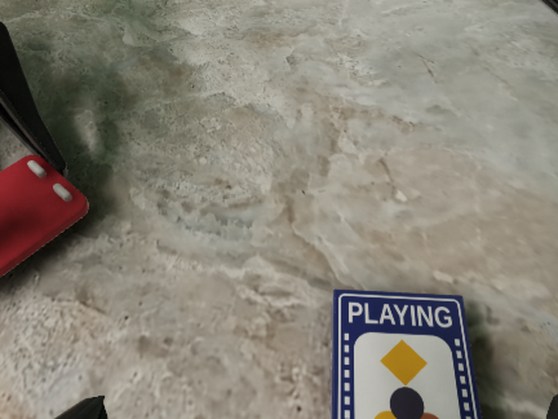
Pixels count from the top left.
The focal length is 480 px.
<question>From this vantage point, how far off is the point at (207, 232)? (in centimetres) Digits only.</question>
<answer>26.8</answer>
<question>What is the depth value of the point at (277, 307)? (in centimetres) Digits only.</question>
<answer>24.2</answer>
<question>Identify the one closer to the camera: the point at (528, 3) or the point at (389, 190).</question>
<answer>point at (389, 190)</answer>
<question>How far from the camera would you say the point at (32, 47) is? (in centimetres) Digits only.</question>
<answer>36.1</answer>
